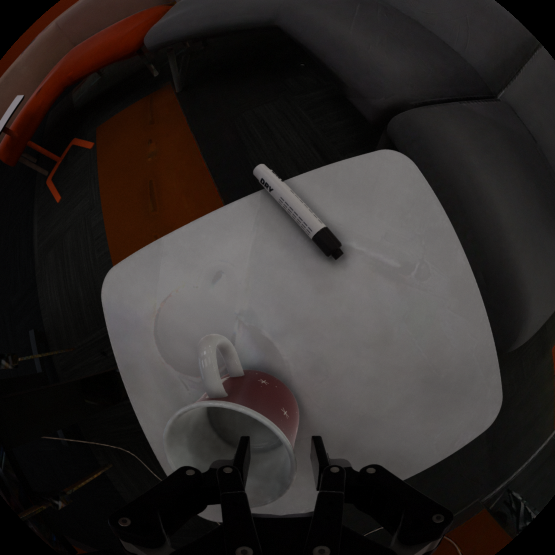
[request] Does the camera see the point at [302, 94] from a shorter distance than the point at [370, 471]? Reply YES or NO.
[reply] NO
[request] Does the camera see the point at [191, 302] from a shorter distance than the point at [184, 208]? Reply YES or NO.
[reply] YES
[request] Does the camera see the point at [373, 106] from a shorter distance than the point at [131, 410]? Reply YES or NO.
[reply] YES
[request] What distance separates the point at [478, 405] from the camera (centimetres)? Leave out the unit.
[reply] 18.1
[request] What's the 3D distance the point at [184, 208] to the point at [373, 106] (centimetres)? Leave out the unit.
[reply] 80.0
